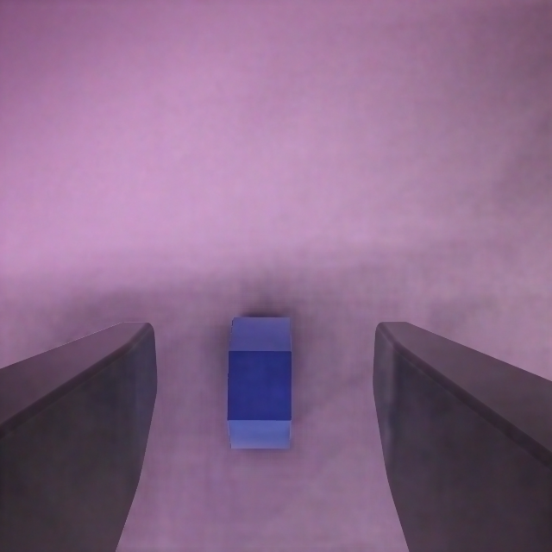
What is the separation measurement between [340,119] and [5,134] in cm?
6.4

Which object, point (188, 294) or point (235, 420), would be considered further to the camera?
point (188, 294)

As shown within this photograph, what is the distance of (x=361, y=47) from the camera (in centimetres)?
12.5

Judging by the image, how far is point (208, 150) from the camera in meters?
0.122

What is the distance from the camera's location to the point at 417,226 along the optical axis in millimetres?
120

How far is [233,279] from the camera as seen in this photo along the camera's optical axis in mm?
118

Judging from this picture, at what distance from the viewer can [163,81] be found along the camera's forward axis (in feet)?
0.405

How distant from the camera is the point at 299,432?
4.53 inches

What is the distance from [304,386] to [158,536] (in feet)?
0.120

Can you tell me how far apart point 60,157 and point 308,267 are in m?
0.051

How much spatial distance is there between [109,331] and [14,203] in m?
0.054

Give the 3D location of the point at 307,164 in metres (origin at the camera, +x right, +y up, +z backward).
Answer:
(0.006, 0.021, -0.121)

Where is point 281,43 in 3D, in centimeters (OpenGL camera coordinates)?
(0.1, 4.5, -12.5)

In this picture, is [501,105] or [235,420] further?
[501,105]

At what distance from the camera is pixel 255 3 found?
0.126 meters

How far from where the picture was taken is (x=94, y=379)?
0.206ft

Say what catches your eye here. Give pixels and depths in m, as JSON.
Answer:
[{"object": "blue block", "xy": [270, 407], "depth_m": 0.090}]

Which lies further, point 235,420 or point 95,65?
point 95,65
